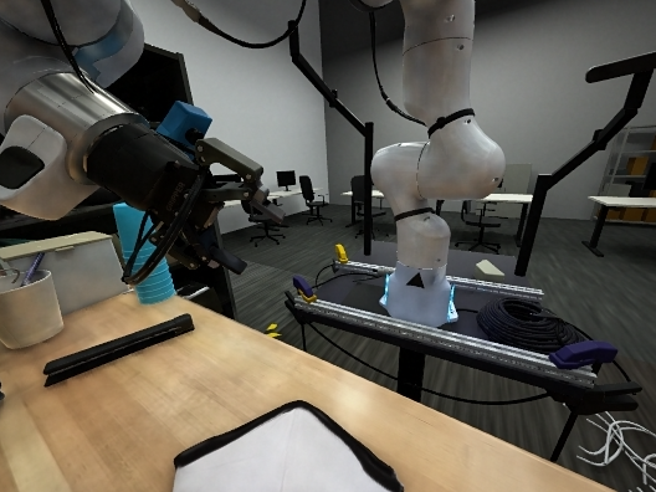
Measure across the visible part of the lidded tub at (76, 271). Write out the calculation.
Real size: about 17.3 cm
Edge pixels: (50, 238), (76, 310)
Size in pixels = sqrt((76 - 50)^2 + (310 - 238)^2) = 77 px
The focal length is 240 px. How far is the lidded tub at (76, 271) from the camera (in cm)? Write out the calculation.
Depth = focal length * real size / size in pixels = 240 * 17.3 / 77 = 53.9 cm
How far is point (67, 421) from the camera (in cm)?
30.8
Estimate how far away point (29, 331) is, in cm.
43.1
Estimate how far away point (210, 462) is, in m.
0.251
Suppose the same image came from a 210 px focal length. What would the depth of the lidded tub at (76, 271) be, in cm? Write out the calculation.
Depth = focal length * real size / size in pixels = 210 * 17.3 / 77 = 47.2 cm
